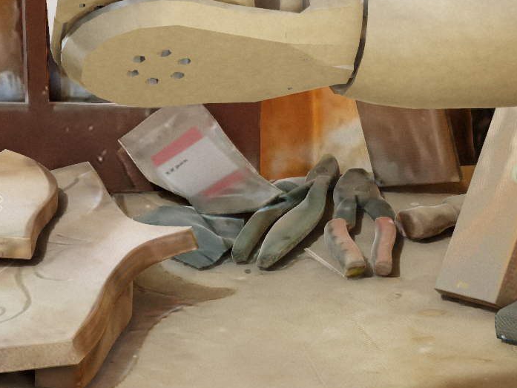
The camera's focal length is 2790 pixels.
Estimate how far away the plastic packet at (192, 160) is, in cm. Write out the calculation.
Physical span ≈ 11.0 cm
Endpoints: (150, 114), (240, 212)
Apparent span = sqrt((240 - 150)^2 + (212 - 114)^2) = 133 px
Depth = focal length * physical span / apparent span = 2790 * 11.0 / 133 = 230.8 cm
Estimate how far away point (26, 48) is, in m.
2.18
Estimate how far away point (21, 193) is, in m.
2.07
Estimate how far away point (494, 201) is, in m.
2.03
